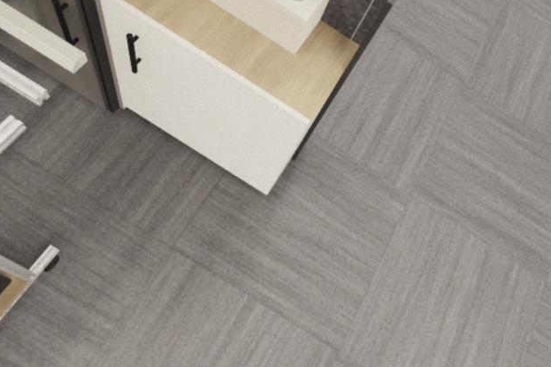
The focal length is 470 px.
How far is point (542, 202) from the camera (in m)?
1.555
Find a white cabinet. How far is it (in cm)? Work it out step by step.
Pixel: (270, 129)
Endpoints: (109, 43), (288, 157)
Apparent size = √((288 − 109)² + (157 − 43)²) = 212 px
Actual size ≈ 45.5 cm
Depth = focal length × actual size ÷ apparent size = 470 × 45.5 ÷ 212 = 100.9 cm
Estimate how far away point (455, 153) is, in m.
1.532
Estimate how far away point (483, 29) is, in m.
1.795
